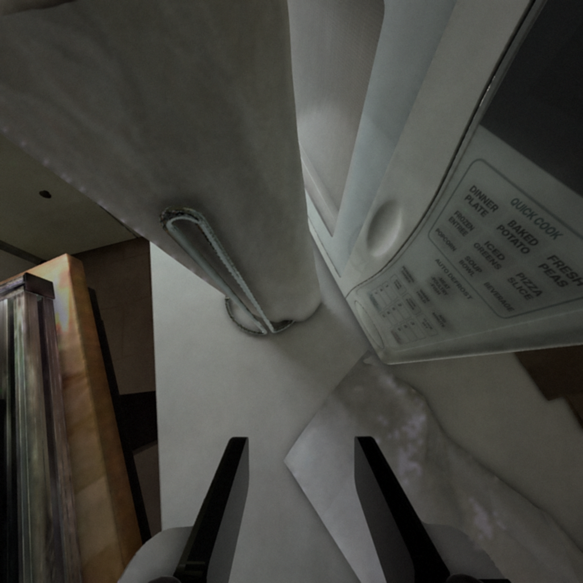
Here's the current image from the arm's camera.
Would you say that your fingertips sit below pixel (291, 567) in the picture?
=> No
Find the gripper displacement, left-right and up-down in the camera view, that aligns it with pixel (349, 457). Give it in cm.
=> Right: 5.9cm and down: 12.0cm
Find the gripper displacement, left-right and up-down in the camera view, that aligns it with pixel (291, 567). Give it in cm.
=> Left: 0.4cm and down: 21.7cm
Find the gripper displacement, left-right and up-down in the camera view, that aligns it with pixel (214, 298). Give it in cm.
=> Left: 13.0cm and up: 4.6cm
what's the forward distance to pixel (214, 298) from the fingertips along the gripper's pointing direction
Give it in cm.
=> 23.8cm
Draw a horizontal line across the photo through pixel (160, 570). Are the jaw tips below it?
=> No
